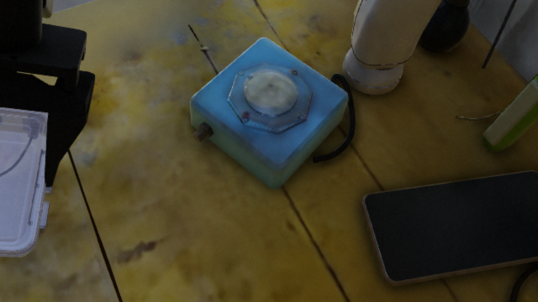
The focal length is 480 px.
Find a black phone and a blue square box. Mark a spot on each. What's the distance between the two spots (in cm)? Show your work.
Black phone: pixel (403, 218), depth ≈ 38.7 cm
Blue square box: pixel (248, 104), depth ≈ 39.2 cm
Difference in the image plane ≈ 15.7 cm
Depth difference = 39.2 - 38.7 = 0.5 cm
Total distance = √(difference in the image plane² + depth difference²) = √(15.7² + 0.5²) = 15.7 cm
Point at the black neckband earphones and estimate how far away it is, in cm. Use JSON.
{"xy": [513, 295], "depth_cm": 36.7}
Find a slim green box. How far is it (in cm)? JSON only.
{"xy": [507, 128], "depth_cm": 40.5}
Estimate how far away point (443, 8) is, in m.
0.459
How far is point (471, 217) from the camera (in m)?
0.392
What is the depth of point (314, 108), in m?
0.402
